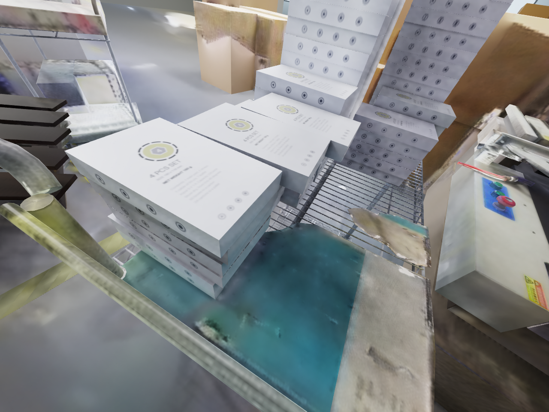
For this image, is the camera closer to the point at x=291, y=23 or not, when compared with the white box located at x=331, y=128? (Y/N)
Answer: N
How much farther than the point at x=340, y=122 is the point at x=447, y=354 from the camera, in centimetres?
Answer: about 21.3 centimetres
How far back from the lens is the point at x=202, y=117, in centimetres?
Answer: about 29.1 centimetres
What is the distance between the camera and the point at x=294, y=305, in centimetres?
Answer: about 29.5 centimetres
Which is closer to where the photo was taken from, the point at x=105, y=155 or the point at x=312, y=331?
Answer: the point at x=105, y=155
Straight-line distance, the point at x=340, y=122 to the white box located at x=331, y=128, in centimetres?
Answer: about 3.6 centimetres
